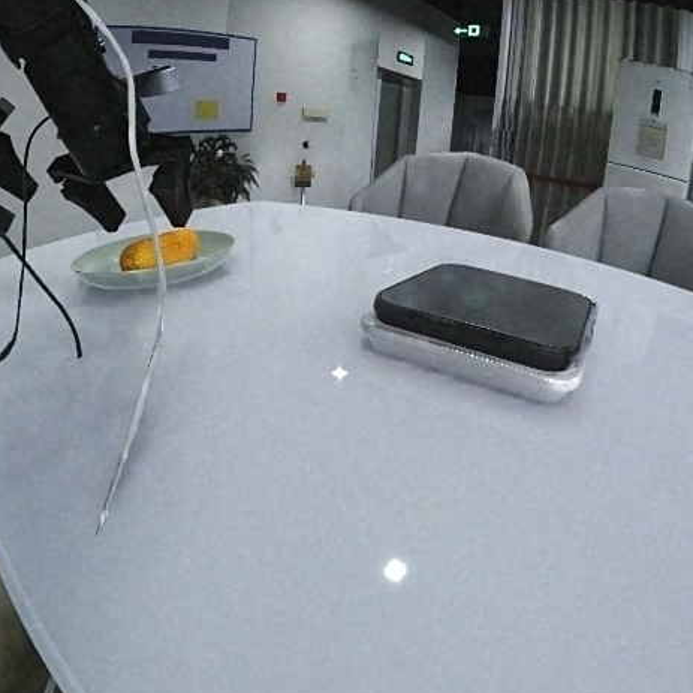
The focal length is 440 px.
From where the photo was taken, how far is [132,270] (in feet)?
1.235

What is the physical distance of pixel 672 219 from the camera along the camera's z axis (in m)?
0.769

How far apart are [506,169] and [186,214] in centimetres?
86.9

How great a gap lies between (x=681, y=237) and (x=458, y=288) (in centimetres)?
81.5

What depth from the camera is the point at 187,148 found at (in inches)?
12.19

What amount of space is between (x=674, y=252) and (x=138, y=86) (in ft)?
3.291

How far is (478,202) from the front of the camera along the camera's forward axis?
103.6 centimetres

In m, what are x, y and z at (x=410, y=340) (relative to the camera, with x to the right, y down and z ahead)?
(0.038, -0.004, 0.259)

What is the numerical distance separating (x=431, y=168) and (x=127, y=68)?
1023 millimetres

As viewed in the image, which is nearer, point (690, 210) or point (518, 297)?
point (518, 297)

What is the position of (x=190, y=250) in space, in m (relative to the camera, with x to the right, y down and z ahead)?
(-0.174, -0.107, 0.462)

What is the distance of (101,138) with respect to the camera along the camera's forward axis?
279mm

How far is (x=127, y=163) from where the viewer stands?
12.17 inches

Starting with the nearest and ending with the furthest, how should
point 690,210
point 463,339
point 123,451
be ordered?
1. point 123,451
2. point 463,339
3. point 690,210

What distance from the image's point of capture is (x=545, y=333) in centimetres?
23.7

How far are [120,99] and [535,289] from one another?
363mm

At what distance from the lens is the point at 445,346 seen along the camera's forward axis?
0.249 m

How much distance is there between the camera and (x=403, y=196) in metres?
1.114

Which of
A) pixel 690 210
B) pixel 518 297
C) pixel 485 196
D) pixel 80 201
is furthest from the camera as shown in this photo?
pixel 485 196

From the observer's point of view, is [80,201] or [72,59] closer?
[72,59]

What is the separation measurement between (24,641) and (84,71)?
3.599ft

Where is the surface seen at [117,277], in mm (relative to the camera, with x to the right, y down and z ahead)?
(-214, -66, 370)

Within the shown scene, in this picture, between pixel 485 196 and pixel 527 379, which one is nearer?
pixel 527 379
